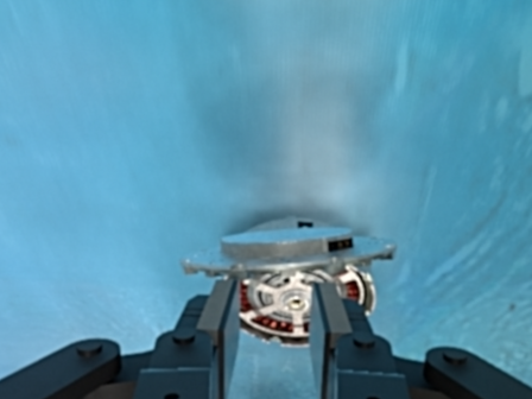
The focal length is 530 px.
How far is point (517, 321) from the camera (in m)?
0.39
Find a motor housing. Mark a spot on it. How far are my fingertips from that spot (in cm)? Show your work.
Where the fingertips would meet: pixel (274, 320), depth ≈ 15.3 cm
Motor housing: pixel (274, 259), depth ≈ 20.4 cm
Ahead = object depth - fingertip depth = 20.4 - 15.3 = 5.1 cm
Right of the fingertips ≈ -0.2 cm
Down from the fingertips ≈ -1.8 cm
Distance = √(ahead² + right² + down²) = √(5.1² + (-0.2)² + (-1.8)²) = 5.4 cm
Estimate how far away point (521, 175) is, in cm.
29.4
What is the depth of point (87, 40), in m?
0.24
